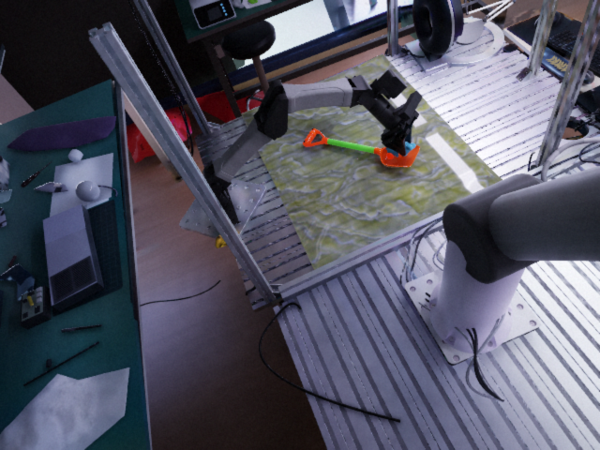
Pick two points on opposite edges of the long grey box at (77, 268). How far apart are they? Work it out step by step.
Actual size ~ 15.9 cm
Edge pixels: (48, 275), (99, 263)
Size in the image = sqrt((99 - 48)**2 + (275 - 263)**2) = 52 px
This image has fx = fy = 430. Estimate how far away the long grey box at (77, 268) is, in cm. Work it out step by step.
Depth = focal length * actual size / size in the image = 430 * 15.9 / 52 = 131.5 cm
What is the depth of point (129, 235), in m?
1.449
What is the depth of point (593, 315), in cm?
94.1
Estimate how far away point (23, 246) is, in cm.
150.9
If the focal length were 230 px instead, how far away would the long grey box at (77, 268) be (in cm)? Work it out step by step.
Depth = focal length * actual size / size in the image = 230 * 15.9 / 52 = 70.3 cm
